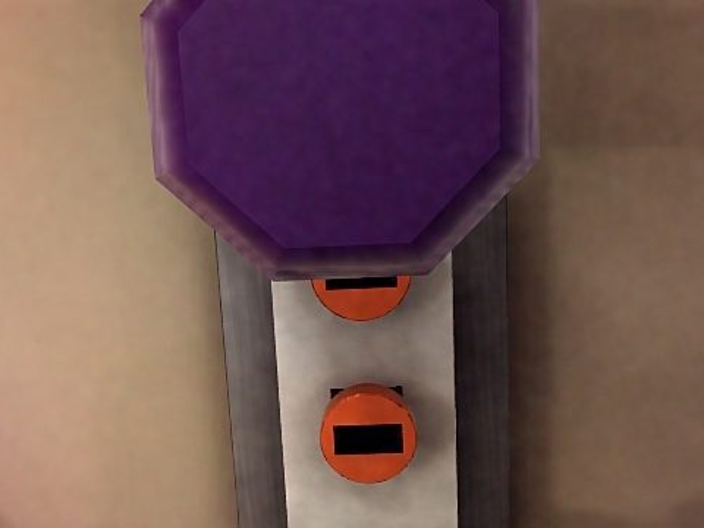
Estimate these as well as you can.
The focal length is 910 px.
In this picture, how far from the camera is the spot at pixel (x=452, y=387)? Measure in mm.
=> 166 mm
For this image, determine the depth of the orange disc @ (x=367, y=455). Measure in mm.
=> 160 mm
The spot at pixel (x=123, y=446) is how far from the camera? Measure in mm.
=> 193 mm
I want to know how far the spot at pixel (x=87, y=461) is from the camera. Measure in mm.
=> 194 mm
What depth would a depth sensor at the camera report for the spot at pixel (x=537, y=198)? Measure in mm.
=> 181 mm
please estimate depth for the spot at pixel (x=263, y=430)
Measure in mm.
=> 184 mm
